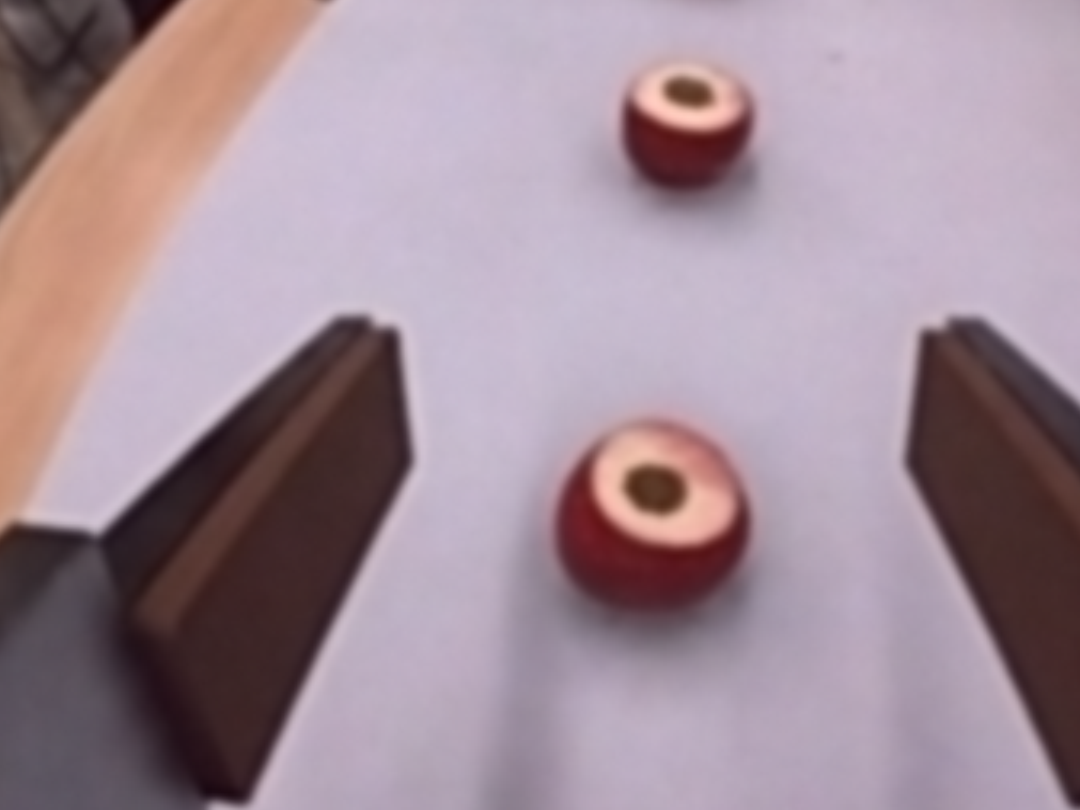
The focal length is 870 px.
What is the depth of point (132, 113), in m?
0.260
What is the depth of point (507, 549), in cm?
13.9
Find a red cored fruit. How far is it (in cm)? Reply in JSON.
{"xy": [655, 552], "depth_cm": 11.9}
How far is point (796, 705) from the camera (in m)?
0.122
